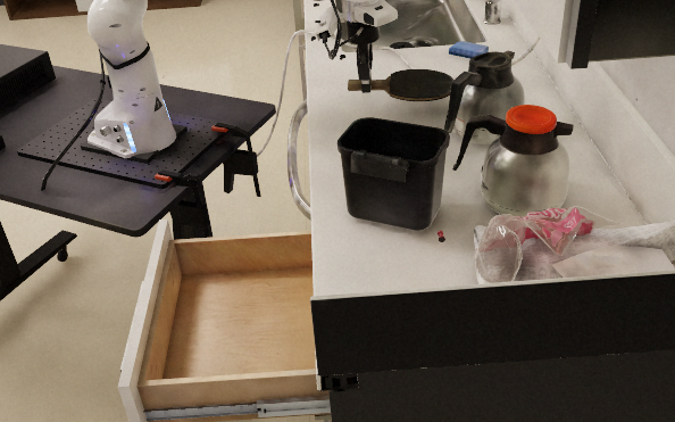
How far off is the black paddle @ (411, 89) from whoever took this picture (feet)? Roughly is fine. Write numbers in words.
Six feet.
How far off is the steel coffee pot @ (517, 174) from whoever took this picture (feet)? Roughly is fine. Write numbers in words.
Four feet.
How far off is the plastic bag @ (507, 240) from whoever took this picture (feet)? Roughly is fine. Write numbers in words.
Four feet.
How far off is the spot at (549, 214) from whoever took this picture (feet)? Roughly is fine. Write numbers in words.
Four feet.
How far off is the spot at (7, 121) from whoever took this picture (feet)? Roughly is fine. Write numbers in words.
Seven feet.
How far off is the black bin @ (403, 184) from whoever took this picture (feet)? Roughly is fine. Write numbers in words.
Four feet.
How much distance separates the camera from the spot at (69, 123) (feet)? Roughly is fine. Write numbers in words.
Six feet.
